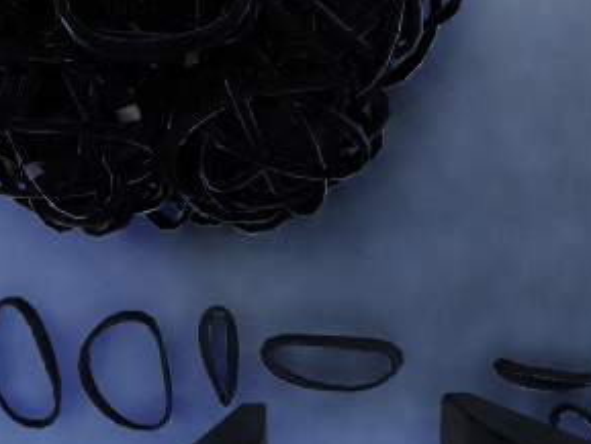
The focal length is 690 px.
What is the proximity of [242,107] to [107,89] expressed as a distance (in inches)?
0.66

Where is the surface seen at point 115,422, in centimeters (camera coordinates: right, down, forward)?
(-3.2, 3.5, 12.1)

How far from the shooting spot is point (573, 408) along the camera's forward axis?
0.408ft

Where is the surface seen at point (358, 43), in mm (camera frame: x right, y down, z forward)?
(8, -22, 89)

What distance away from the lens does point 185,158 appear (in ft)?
0.346

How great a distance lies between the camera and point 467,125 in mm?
118

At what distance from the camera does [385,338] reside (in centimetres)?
12.3

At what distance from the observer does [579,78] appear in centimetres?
11.8

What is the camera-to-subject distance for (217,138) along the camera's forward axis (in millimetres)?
89

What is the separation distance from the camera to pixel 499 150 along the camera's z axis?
0.119 m

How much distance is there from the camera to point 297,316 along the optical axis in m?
0.122

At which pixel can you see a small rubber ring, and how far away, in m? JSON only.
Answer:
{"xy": [397, 357], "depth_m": 0.121}

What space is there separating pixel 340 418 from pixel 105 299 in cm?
4.7

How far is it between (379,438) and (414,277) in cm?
3.2
